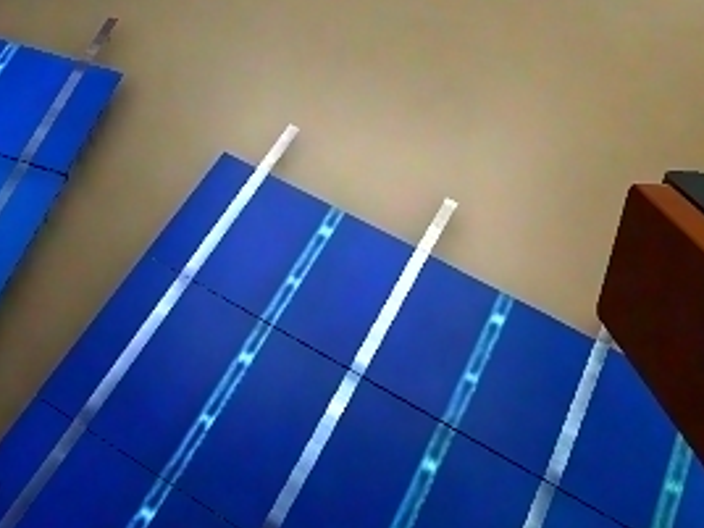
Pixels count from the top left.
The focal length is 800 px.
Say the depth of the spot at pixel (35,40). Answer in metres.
~0.175 metres
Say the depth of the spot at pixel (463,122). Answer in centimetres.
~18.4 centimetres
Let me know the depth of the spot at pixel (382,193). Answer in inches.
~6.7 inches
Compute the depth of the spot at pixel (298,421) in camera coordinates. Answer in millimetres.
~141 millimetres
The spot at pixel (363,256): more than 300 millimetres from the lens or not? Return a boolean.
False
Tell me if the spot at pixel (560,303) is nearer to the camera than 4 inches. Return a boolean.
False
